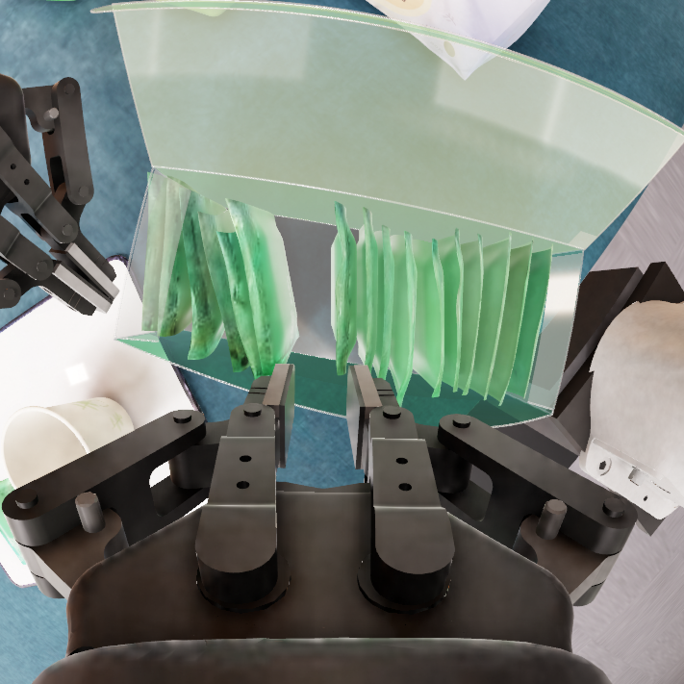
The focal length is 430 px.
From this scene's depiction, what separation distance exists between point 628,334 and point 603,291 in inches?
3.02

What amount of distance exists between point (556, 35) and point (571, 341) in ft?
0.919

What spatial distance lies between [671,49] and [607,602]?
1.777 metres

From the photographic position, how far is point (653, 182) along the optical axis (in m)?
1.084

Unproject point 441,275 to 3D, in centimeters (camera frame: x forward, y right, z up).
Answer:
(22.1, 5.3, 3.5)

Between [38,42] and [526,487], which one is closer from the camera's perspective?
[526,487]

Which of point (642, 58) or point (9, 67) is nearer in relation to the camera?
point (9, 67)

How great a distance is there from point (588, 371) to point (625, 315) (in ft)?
0.182

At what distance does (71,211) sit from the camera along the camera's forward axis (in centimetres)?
15.7

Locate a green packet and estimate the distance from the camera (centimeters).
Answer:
(340, 325), 21.3 centimeters

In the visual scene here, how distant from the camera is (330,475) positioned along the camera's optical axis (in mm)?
307

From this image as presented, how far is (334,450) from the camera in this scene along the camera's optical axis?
1.000 feet

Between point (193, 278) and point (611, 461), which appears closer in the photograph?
point (193, 278)

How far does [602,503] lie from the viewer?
0.074 m

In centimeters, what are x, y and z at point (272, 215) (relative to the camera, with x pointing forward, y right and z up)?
(28.0, -4.7, 8.7)

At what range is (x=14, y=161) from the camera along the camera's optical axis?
0.119m

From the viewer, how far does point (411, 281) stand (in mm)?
216

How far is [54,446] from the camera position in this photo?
0.252m
